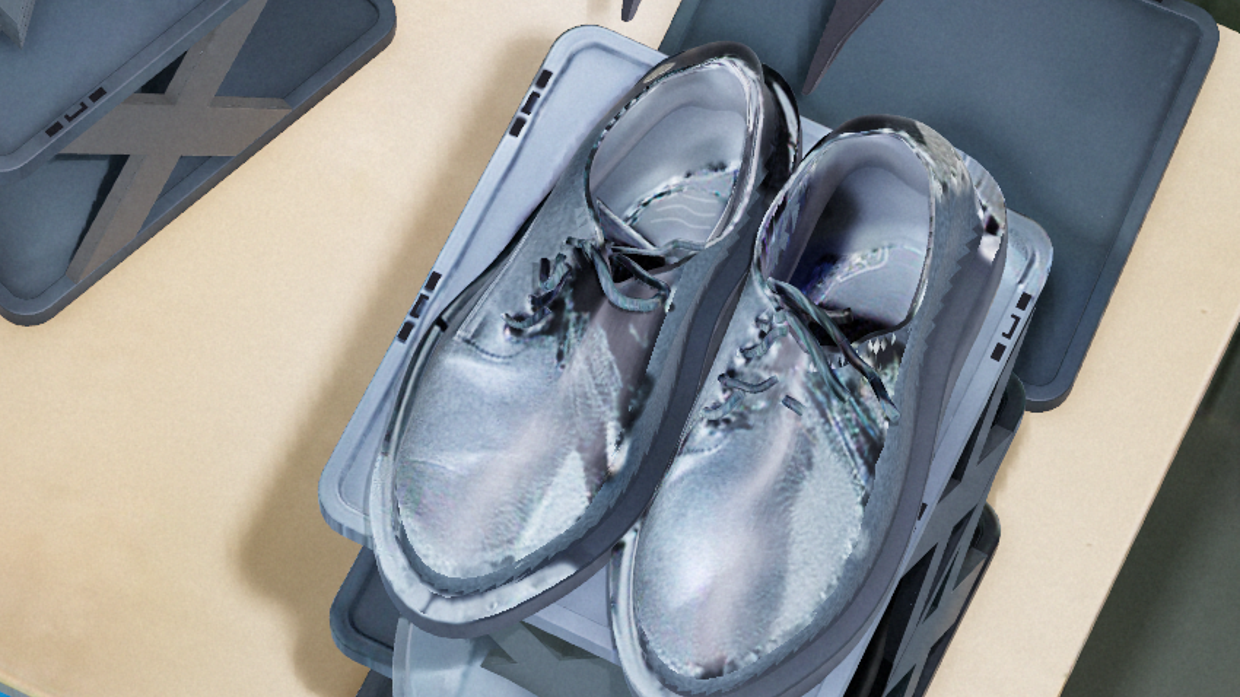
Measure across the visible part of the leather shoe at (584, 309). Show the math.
True size: about 28.0 cm
Endpoints: (437, 637), (703, 45)
Size in pixels = sqrt((703 - 437)^2 + (637 - 45)^2) = 649 px
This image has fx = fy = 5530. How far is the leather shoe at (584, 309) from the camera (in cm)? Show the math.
Depth = focal length * true size / size in pixels = 5530 * 28.0 / 649 = 238.6 cm
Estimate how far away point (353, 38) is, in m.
2.877
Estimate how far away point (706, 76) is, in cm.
240.9
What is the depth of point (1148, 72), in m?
2.870
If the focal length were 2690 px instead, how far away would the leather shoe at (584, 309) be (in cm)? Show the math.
Depth = focal length * true size / size in pixels = 2690 * 28.0 / 649 = 116.1 cm
